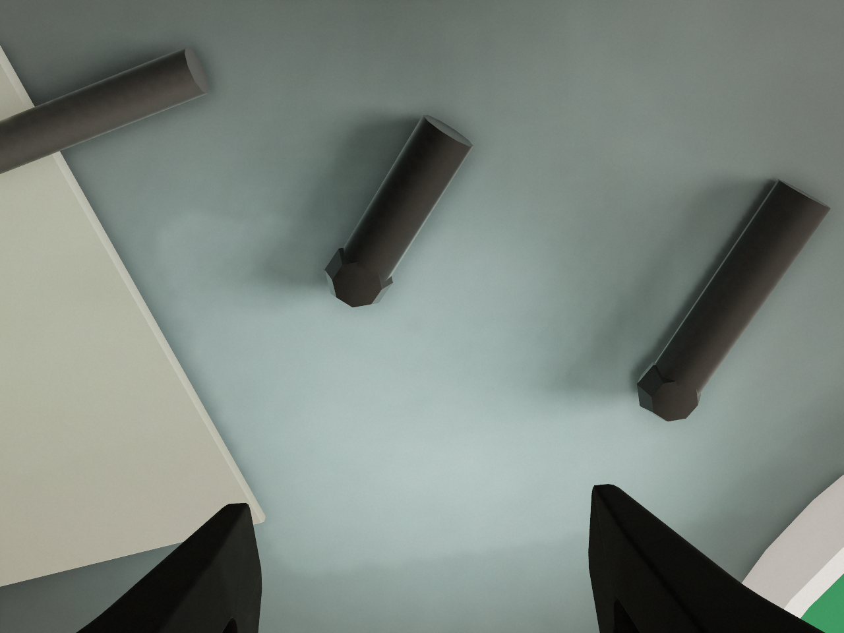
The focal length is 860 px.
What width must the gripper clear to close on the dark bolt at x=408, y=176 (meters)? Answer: 0.016 m
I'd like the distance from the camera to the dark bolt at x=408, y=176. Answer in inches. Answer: 9.0 in
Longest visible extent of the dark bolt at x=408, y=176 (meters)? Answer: 0.056 m
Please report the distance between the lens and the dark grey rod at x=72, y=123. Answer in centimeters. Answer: 22.5 cm
